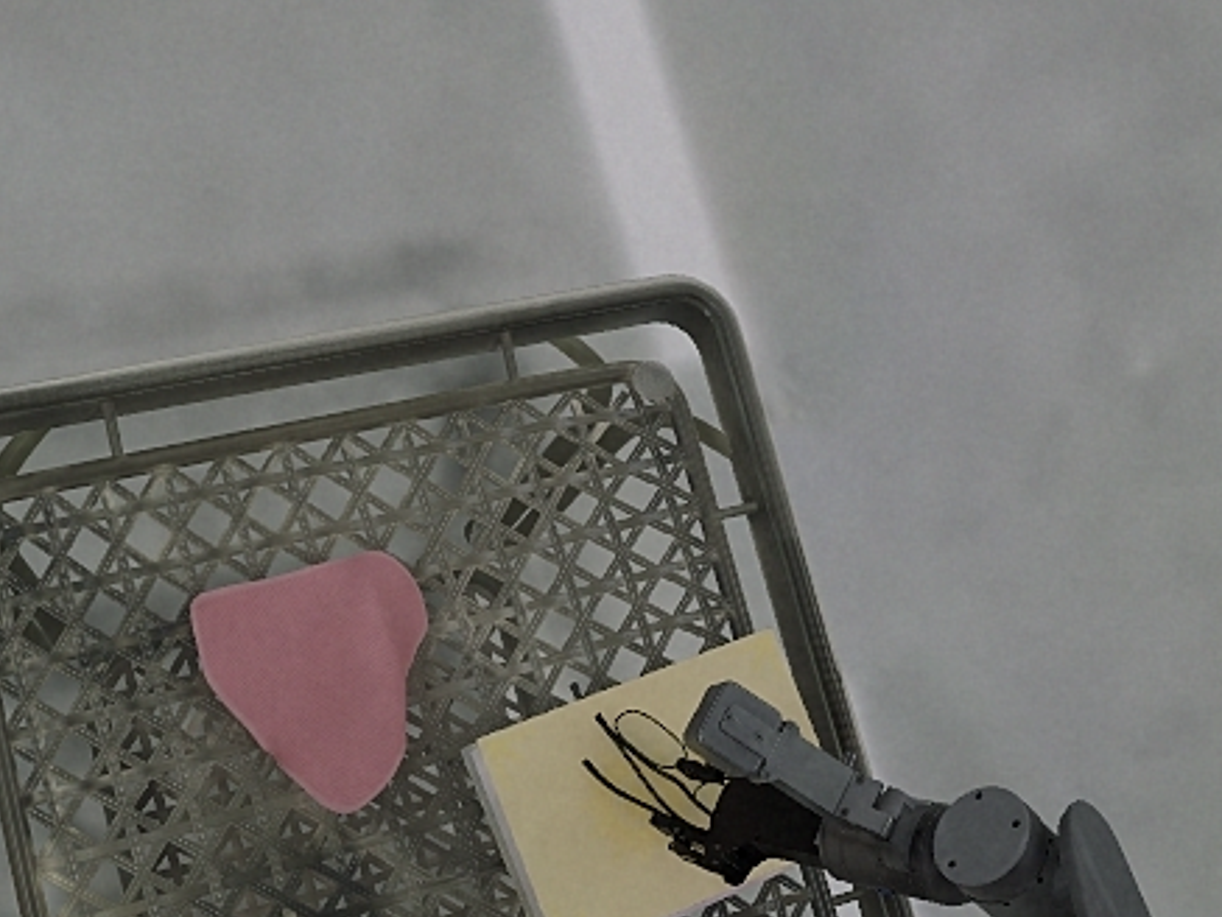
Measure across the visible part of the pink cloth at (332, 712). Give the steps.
Actual size ≈ 16.3 cm
Edge pixels: (296, 570), (357, 810)
Size in pixels = √((357 − 296)² + (810 − 570)²) = 248 px
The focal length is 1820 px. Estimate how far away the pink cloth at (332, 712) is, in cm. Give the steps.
Distance from the camera = focal length × actual size / size in pixels = 1820 × 16.3 / 248 = 119.6 cm
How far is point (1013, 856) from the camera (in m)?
0.955
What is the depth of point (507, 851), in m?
1.224
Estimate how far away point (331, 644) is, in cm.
119.5
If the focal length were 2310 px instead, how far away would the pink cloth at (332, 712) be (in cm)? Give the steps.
Distance from the camera = focal length × actual size / size in pixels = 2310 × 16.3 / 248 = 151.8 cm
